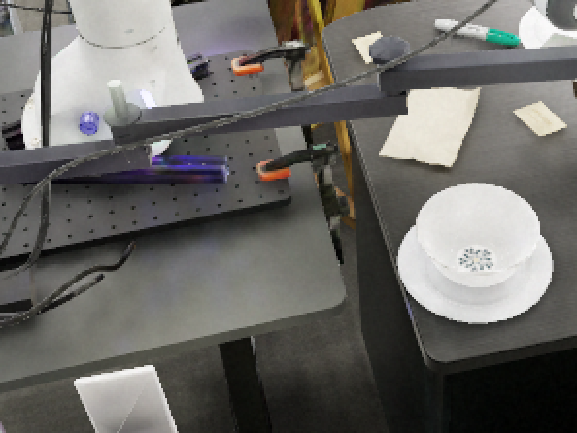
measured depth of the white bowl at (475, 230): 131 cm.
Euclidean the point at (53, 131)–the point at (45, 232): 13 cm.
the point at (257, 4) vs the point at (53, 131) farther: The point at (257, 4).
